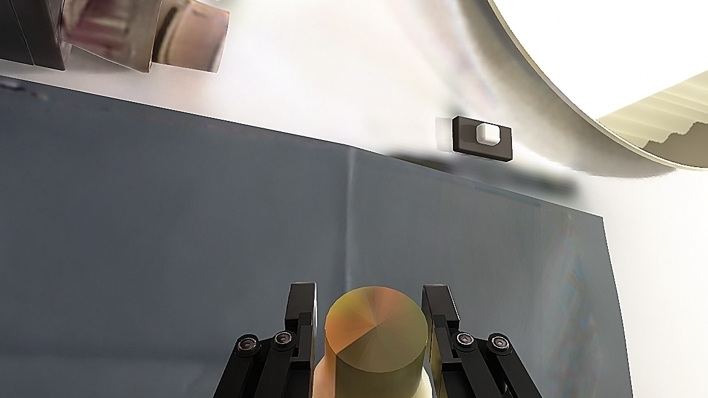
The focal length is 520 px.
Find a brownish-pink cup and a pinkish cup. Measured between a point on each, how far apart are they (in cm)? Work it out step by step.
Brownish-pink cup: at (116, 8), depth ≈ 36.9 cm
Pinkish cup: at (204, 26), depth ≈ 39.9 cm
Offset in the image plane ≈ 5.4 cm
Depth offset = 39.9 − 36.9 = 3.0 cm
Distance = √(offset in the image plane² + depth offset²) = √(5.4² + 3.0²) = 6.2 cm
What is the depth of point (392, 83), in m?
0.543
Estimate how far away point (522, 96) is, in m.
0.615
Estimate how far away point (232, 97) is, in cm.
46.4
